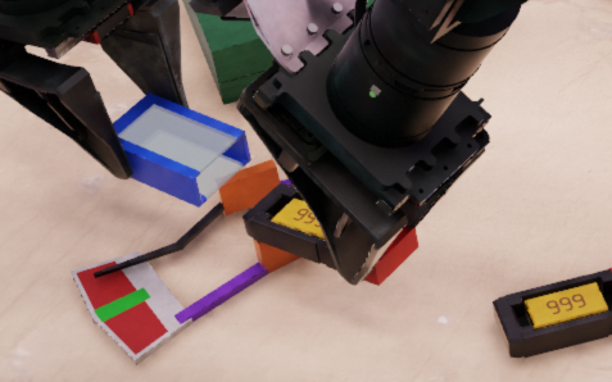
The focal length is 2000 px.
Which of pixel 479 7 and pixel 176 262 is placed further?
pixel 176 262

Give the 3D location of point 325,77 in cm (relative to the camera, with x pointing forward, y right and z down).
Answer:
(96.9, 0.9, -5.5)

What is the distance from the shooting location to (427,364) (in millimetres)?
1052

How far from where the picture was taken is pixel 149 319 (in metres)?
1.104

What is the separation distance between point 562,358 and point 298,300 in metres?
0.154

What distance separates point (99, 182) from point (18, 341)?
0.134 metres

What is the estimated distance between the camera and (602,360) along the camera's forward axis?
40.75 inches

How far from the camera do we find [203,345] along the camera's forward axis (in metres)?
1.089

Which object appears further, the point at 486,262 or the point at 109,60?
the point at 109,60

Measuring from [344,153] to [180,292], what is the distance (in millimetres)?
204

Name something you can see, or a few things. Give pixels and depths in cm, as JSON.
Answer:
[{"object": "sleeve", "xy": [162, 139], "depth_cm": 111.7}, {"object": "gold bar", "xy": [535, 310], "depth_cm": 105.1}]

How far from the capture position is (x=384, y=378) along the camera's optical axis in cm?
104.9

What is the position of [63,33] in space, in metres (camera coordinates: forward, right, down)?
(1.075, -0.130, -0.084)

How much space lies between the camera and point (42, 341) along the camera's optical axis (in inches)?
43.73

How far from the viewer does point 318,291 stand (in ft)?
3.632

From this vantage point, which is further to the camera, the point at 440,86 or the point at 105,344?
the point at 105,344

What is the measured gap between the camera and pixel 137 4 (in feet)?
3.640

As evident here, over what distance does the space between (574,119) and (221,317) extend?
0.248 meters
